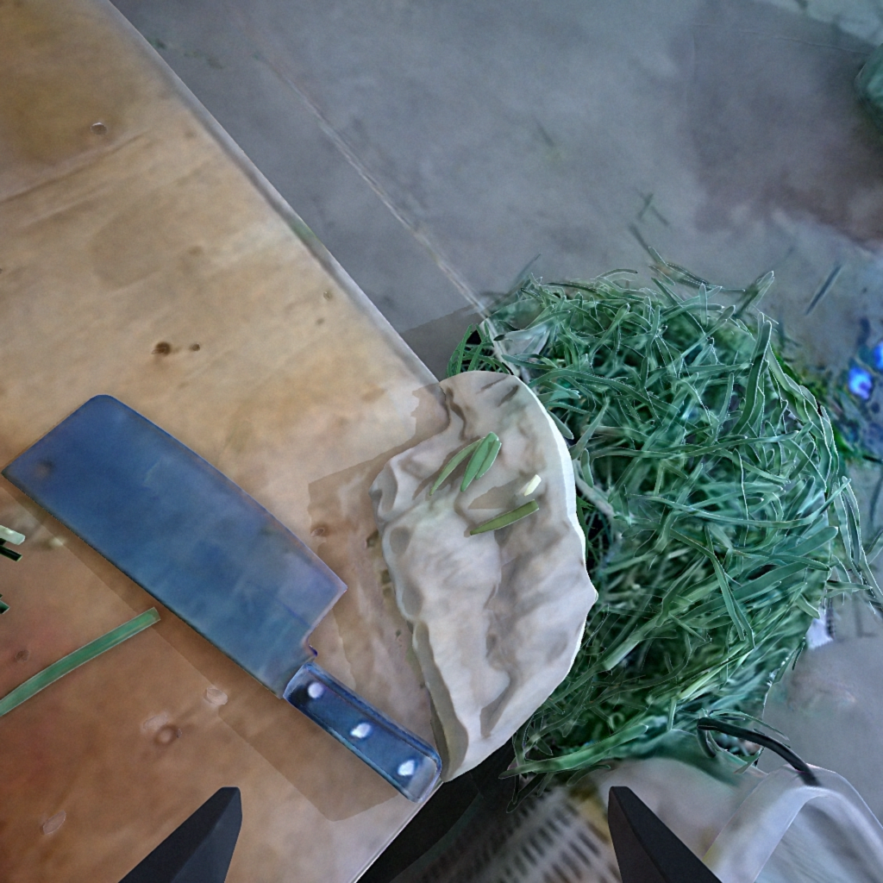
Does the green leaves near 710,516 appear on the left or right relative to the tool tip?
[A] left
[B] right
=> [B] right
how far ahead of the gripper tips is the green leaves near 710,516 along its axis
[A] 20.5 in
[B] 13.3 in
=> [B] 13.3 in
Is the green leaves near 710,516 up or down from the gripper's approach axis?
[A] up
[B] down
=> [B] down
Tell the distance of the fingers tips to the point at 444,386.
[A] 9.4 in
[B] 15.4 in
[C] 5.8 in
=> [A] 9.4 in
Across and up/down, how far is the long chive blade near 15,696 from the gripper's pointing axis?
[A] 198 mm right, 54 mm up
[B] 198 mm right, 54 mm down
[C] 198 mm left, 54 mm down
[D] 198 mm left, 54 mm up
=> [C] 198 mm left, 54 mm down
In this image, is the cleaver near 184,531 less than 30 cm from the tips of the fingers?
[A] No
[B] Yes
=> [B] Yes
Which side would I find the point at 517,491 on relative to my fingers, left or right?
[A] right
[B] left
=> [A] right
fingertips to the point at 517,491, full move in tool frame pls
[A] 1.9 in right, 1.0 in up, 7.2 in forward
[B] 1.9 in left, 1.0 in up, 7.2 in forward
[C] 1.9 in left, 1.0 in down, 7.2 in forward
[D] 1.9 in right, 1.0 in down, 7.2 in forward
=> [A] 1.9 in right, 1.0 in up, 7.2 in forward
